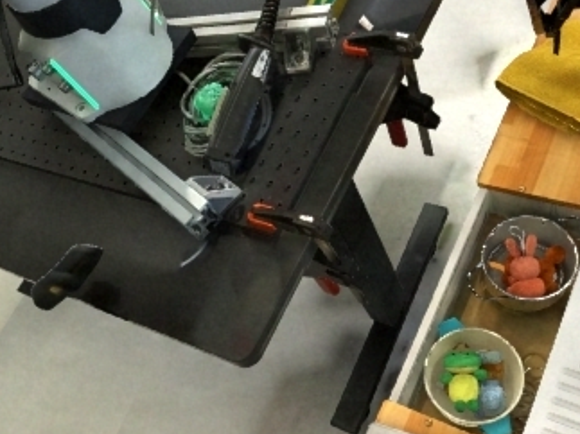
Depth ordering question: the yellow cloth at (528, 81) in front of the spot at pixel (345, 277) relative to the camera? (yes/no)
No
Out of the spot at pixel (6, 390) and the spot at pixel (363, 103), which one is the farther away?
The spot at pixel (6, 390)
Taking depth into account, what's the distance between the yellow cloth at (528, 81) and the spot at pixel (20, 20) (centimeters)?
64.5 centimeters
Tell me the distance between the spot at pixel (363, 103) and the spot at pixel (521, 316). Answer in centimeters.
36.0 centimeters
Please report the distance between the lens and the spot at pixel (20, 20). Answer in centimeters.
68.8 centimeters
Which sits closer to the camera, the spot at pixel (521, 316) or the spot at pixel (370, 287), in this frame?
The spot at pixel (521, 316)
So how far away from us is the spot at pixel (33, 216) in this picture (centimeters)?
81.3 centimeters
